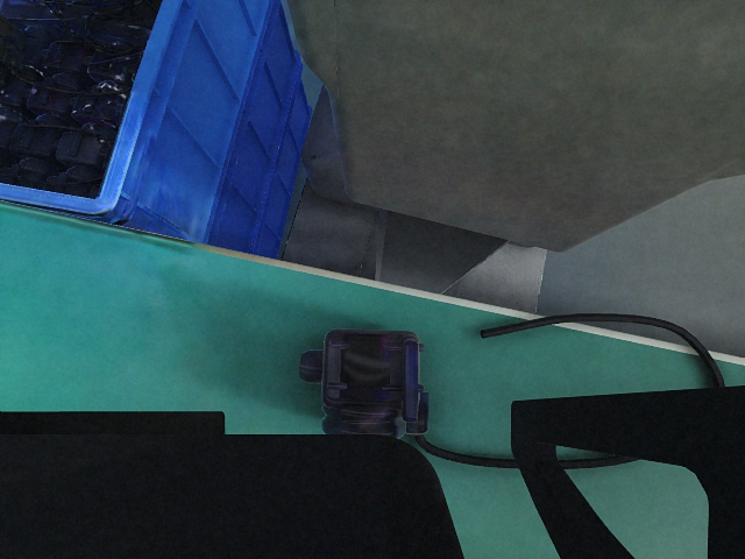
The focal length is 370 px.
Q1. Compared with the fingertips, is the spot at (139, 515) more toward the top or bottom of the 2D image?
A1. The spot at (139, 515) is closer to the bottom edge than the fingertips.

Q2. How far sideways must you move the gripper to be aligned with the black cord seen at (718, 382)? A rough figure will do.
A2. 17 cm to the right, roughly.

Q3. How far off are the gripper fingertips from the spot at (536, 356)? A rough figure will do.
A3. 12 cm.

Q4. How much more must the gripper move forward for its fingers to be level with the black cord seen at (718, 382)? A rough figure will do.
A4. That'd be 7 cm.

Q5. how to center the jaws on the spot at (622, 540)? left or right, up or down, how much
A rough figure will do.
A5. Move the gripper 12 cm to the right and 8 cm down.

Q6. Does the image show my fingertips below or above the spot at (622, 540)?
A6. The fingertips appear above the spot at (622, 540) in the image.

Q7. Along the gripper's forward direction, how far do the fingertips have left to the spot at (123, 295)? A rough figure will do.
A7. It's 8 cm.

